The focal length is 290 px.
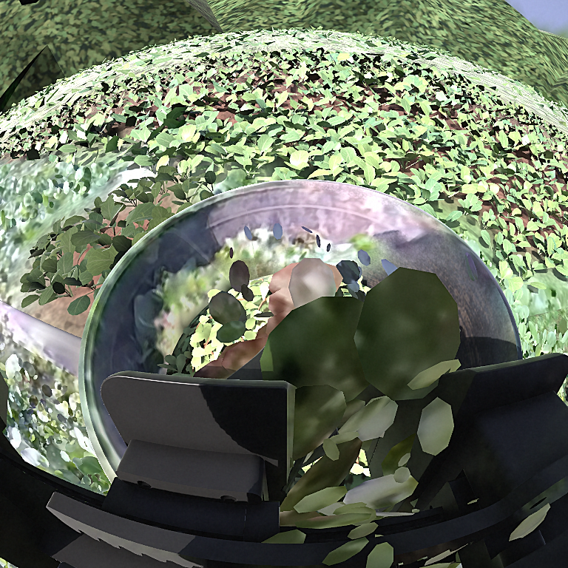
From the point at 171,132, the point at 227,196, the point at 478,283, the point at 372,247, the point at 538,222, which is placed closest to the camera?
the point at 478,283

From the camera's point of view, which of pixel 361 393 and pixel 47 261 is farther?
pixel 47 261

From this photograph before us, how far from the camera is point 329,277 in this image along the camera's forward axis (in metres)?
0.069

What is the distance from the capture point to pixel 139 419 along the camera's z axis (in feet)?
0.121

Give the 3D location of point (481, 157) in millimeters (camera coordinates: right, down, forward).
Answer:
(976, -628, 1085)

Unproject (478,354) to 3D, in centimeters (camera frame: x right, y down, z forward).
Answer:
(17.0, 6.2, 20.6)

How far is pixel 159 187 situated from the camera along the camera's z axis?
2.879 ft

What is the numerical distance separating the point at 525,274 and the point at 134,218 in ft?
3.972

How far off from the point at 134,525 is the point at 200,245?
304mm

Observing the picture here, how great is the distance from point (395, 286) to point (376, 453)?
5.5 cm

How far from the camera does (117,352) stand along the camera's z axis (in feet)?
0.690

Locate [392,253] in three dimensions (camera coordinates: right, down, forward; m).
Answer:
(0.126, -0.036, 0.315)

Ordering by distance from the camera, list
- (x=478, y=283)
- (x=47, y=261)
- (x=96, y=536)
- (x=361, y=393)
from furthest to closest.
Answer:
(x=47, y=261), (x=478, y=283), (x=361, y=393), (x=96, y=536)

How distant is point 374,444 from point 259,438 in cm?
4.7

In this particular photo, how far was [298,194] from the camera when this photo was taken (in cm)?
31.4

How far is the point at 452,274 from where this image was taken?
0.820 ft

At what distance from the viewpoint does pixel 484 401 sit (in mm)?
35

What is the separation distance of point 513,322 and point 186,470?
0.773ft

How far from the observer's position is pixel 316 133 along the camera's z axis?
3.563 feet

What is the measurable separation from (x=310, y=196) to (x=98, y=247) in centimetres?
65.7

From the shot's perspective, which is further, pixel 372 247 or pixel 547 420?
pixel 372 247

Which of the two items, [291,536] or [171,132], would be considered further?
[171,132]

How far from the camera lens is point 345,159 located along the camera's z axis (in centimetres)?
95.3
